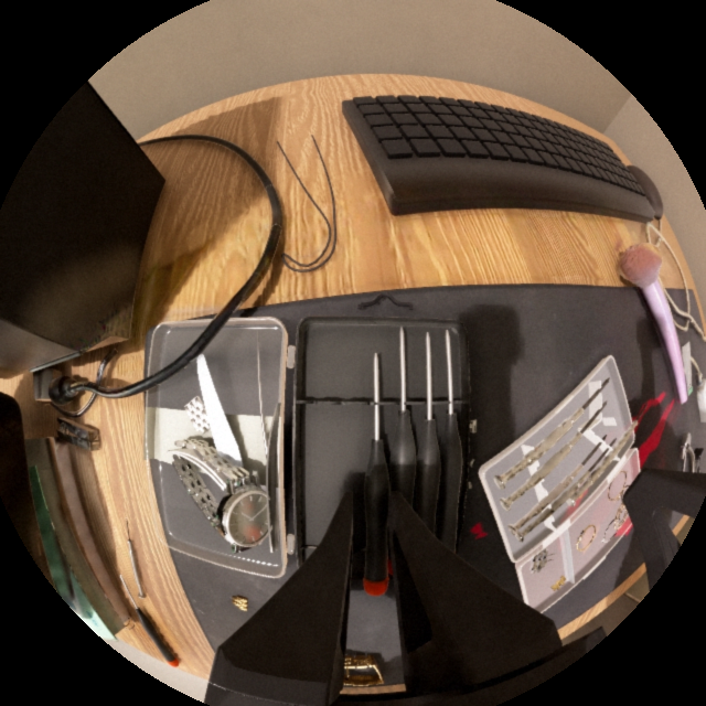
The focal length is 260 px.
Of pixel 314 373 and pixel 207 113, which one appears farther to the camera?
pixel 207 113

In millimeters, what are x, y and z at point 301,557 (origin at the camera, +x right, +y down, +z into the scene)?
(-24, 95, 95)

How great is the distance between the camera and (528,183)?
0.12 meters

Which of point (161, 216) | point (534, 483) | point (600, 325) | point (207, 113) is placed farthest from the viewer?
point (207, 113)

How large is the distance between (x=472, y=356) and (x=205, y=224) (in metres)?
0.17

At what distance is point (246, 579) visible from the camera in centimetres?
9.5

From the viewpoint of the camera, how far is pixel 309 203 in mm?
136

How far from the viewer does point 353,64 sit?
178 millimetres

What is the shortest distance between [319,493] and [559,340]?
0.486ft

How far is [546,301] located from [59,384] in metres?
0.32

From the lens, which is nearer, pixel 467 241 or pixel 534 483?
pixel 534 483

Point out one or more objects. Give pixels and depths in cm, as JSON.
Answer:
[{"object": "black keyboard", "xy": [437, 141], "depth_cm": 12.5}, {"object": "black power cable", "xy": [62, 391], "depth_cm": 10.1}, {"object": "orange capped screwdriver", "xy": [375, 542], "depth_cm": 8.8}, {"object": "lavender makeup brush", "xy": [635, 263], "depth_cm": 10.3}, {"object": "silver wristwatch", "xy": [228, 522], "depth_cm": 7.6}]

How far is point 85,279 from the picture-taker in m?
0.09

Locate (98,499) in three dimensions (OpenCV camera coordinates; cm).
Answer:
(-18.3, 10.5, 10.3)

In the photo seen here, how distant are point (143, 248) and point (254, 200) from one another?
8.9 cm

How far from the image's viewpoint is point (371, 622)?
0.290 ft

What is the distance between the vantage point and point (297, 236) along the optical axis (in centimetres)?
13.2

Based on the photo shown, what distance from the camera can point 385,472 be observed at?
0.10m
